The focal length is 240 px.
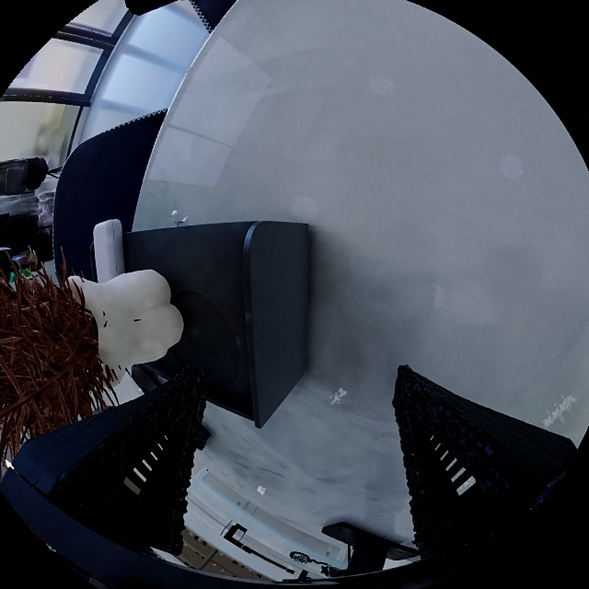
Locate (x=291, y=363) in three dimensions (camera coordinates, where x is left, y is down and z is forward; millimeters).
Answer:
(3, 55, 190)

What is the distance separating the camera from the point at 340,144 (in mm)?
164

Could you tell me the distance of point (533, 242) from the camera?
11.8 centimetres

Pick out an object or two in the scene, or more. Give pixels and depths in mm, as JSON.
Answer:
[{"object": "reddish-brown artificial plant", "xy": [51, 328], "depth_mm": 70}, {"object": "white rounded rectangular block", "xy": [112, 254], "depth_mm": 186}]

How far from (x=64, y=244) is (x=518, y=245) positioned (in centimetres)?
58.6

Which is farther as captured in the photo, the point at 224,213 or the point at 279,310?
the point at 224,213

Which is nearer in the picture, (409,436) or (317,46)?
(409,436)

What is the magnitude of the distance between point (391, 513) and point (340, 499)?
0.267 ft

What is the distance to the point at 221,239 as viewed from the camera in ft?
0.469

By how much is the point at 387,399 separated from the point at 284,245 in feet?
0.537

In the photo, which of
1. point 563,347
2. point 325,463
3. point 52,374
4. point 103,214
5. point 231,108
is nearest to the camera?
point 52,374

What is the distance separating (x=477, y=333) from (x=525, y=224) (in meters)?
0.095

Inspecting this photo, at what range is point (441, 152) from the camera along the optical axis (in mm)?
134

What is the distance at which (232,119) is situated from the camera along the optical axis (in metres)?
0.194

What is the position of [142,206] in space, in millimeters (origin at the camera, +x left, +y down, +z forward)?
(212, -122, 278)

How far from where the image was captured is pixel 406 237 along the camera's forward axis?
16.3 centimetres

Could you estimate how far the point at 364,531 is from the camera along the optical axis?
256mm

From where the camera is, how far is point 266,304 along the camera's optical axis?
0.143 metres
